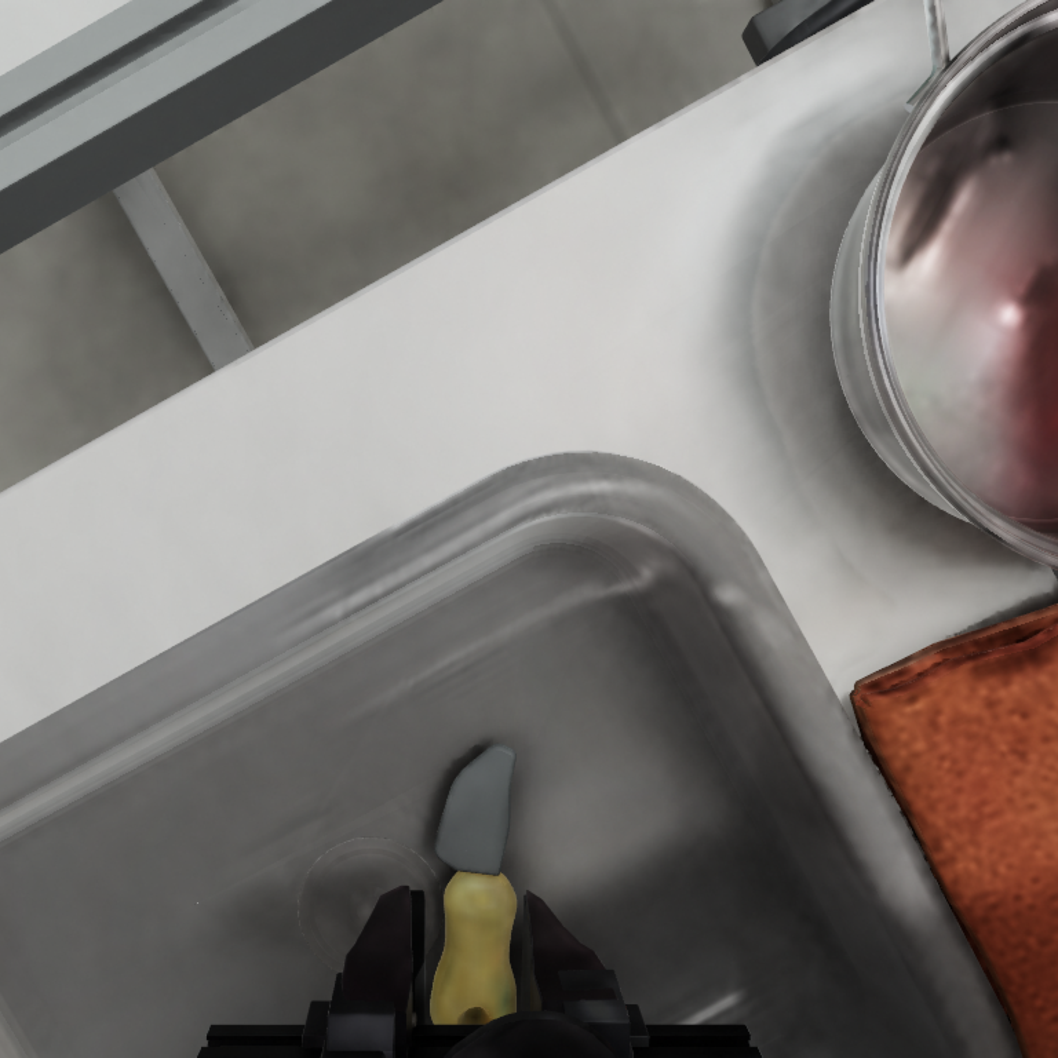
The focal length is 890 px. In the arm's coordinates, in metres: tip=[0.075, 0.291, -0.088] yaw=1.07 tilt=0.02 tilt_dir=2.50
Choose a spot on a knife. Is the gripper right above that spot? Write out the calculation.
Knife: pixel (478, 926)
Going straight down, the gripper lands at: (469, 913)
Offset right in the image: about 0.002 m
Offset up in the image: about -0.004 m
Image right, in the arm's axes = (cos(yaw), sin(yaw)) = (cos(1.07), sin(1.07)) = (0.480, 0.877)
Image up, in the arm's axes = (-sin(yaw), cos(yaw)) = (-0.877, 0.480)
Move = offset right * image right + offset up * image up = 0.002 * (0.480, 0.877) + (-0.004) * (-0.877, 0.480) = (0.004, 0.000) m
Goal = tip + move = (0.075, 0.291) + (0.004, 0.000) = (0.079, 0.291) m
Length of the move = sqrt(0.004^2 + 0.000^2) = 0.004 m
Lined up (within 0.02 m)? 0.004 < 0.02, so yes
